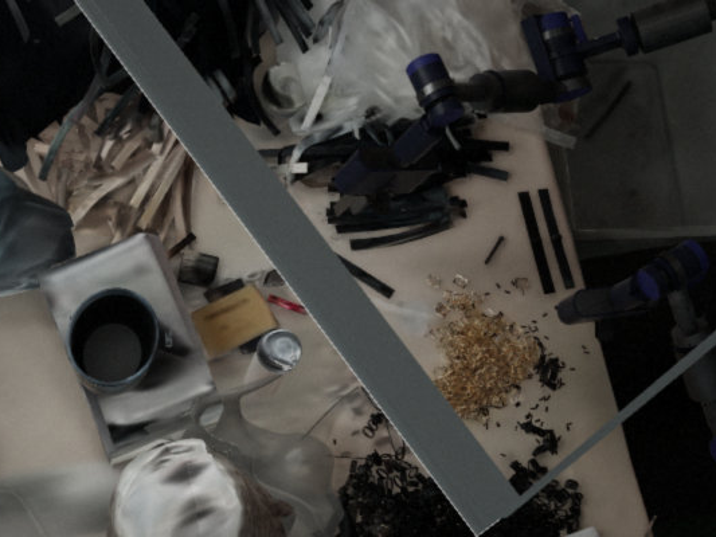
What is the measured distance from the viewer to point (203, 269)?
290.6 centimetres

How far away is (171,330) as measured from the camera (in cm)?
272.3

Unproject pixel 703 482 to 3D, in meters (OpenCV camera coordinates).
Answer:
(0.697, 0.432, 3.356)

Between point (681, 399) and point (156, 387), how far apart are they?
1.203m

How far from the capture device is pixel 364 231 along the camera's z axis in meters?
3.005

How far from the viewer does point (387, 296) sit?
2.967 meters

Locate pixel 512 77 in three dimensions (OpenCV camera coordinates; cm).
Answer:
(25.1, -31.1, 270.6)

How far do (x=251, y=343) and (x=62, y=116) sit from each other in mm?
528

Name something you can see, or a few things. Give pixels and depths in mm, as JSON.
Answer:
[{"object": "dark round container", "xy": [113, 325], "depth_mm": 2710}, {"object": "flat strap", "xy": [358, 275], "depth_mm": 2970}]

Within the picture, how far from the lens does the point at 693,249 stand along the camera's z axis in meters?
2.644

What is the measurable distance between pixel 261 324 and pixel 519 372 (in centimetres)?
46.8

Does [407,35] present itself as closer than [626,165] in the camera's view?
Yes

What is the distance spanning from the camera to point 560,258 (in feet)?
10.048

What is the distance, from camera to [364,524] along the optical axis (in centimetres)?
279.2

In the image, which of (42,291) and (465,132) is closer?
(42,291)

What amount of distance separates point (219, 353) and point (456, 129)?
2.075 ft

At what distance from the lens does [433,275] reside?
2.998m
